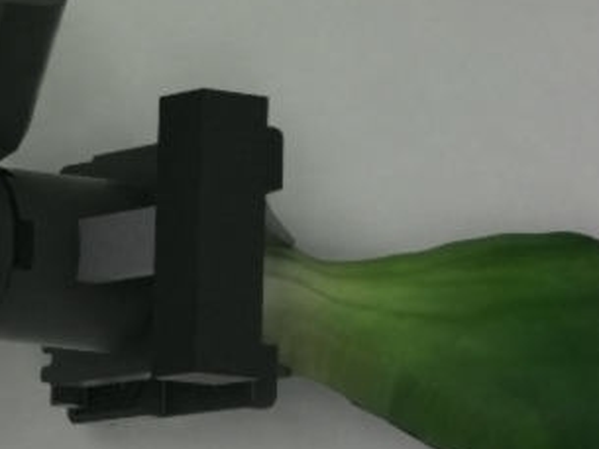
Question: Say how far point (103, 253) is from the green leafy vegetable at (501, 355).
Answer: 0.17 m.

Question: What distance is the green leafy vegetable at (501, 355) from the camera at?
Answer: 1.82 m.

Question: Next, the distance between point (213, 118) and point (97, 289).
Answer: 0.09 m.

